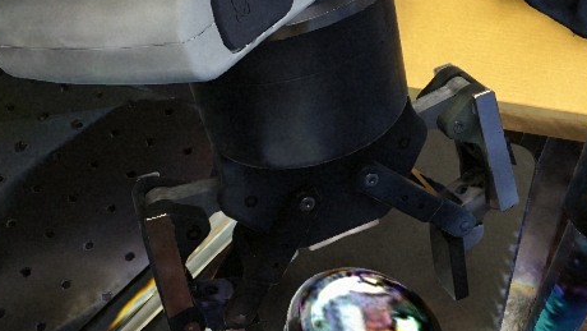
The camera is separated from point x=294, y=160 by 22.5 centimeters.
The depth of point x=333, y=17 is 20.1 centimeters.
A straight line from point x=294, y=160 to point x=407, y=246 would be 18.7 centimeters long.
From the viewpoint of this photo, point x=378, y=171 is 25.8 centimeters away.
